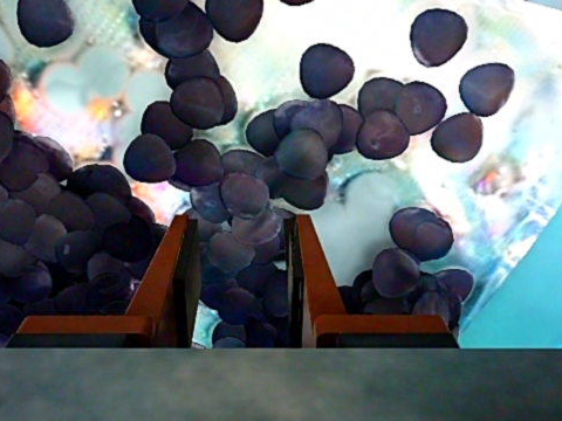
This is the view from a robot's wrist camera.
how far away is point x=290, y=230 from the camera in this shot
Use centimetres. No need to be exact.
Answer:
17
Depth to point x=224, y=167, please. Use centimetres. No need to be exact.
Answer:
21
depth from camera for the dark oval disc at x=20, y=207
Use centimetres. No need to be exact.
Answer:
21
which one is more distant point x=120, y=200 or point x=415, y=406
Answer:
point x=120, y=200
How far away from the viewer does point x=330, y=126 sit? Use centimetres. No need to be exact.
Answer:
21
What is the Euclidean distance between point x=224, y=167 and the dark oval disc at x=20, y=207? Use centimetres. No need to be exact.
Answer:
8
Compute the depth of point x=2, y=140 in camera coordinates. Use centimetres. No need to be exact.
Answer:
20
